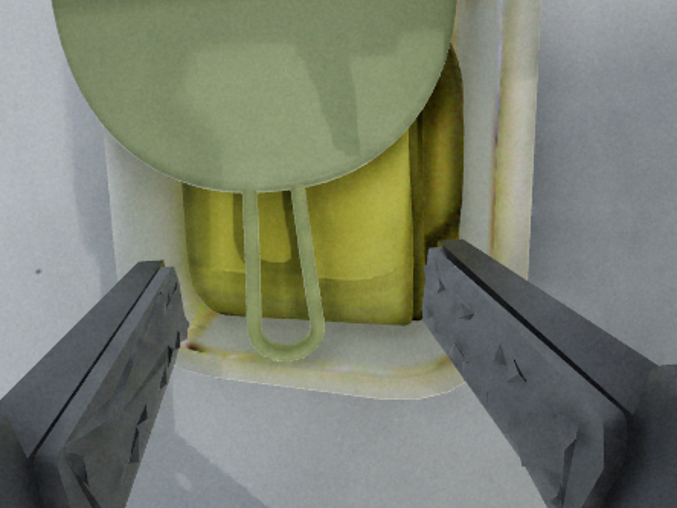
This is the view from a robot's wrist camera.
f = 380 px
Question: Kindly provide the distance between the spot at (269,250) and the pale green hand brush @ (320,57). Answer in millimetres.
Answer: 65 mm

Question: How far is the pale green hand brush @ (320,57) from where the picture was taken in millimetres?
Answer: 109 mm

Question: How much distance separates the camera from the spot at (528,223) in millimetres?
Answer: 97 mm

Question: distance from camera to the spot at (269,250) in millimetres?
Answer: 137 mm

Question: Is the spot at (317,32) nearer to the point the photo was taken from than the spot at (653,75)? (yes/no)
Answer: yes

